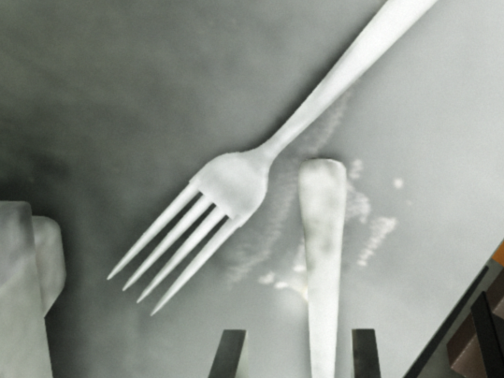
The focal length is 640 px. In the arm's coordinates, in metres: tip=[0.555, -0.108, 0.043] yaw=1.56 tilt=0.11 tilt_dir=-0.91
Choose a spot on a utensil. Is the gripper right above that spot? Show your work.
Utensil: pixel (322, 289)
Going straight down, the gripper lands at: (317, 274)
Offset right in the image ≈ 0.002 m
Offset up in the image ≈ -0.006 m
Image right, in the arm's axes = (cos(yaw), sin(yaw)) = (cos(1.56), sin(1.56)) = (0.011, 1.000)
Image up, in the arm's axes = (-sin(yaw), cos(yaw)) = (-1.000, 0.011)
Move = offset right × image right + offset up × image up = 0.002 × (0.011, 1.000) + (-0.006) × (-1.000, 0.011) = (0.006, 0.002) m
Goal = tip + move = (0.555, -0.108) + (0.006, 0.002) = (0.561, -0.106) m
Length of the move = √(0.006² + 0.002²) = 0.006 m
Lined up (within 0.02 m)? 0.006 < 0.02, so yes
